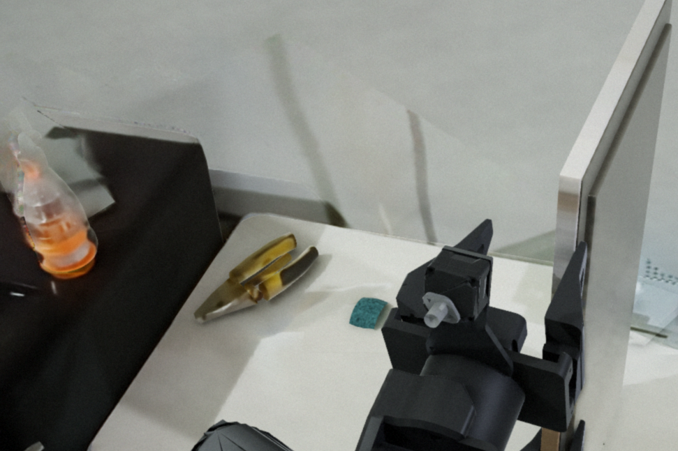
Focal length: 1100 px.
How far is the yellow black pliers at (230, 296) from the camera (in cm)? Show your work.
Physical size ≈ 12.1 cm
Edges: (197, 320), (290, 255)
Apparent size = √((290 - 197)² + (320 - 255)²) = 113 px
Distance from the camera = focal length · physical size / apparent size = 1100 · 12.1 / 113 = 117.8 cm
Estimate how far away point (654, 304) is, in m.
1.14
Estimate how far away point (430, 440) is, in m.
0.56
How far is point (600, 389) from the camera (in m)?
0.87
